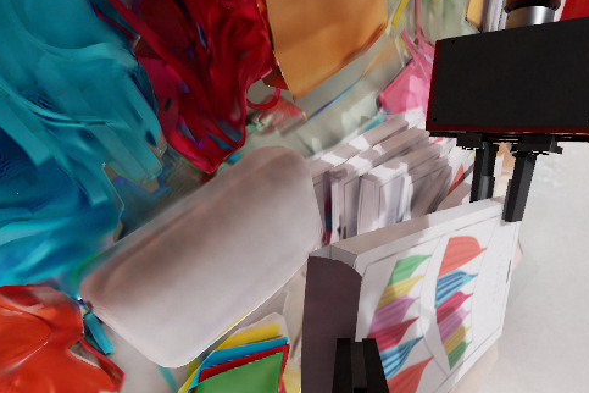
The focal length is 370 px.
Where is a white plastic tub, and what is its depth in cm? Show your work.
Location: (184, 260)
Opposite edges: (112, 329), (314, 191)
Size in pixels = sqrt((314 - 112)^2 + (329 - 191)^2) = 245 px
Real size: about 19.3 cm
Distance from the camera = focal length * real size / size in pixels = 370 * 19.3 / 245 = 29.1 cm
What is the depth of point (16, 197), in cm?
21.6
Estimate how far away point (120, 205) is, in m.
0.264
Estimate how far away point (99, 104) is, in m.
0.227
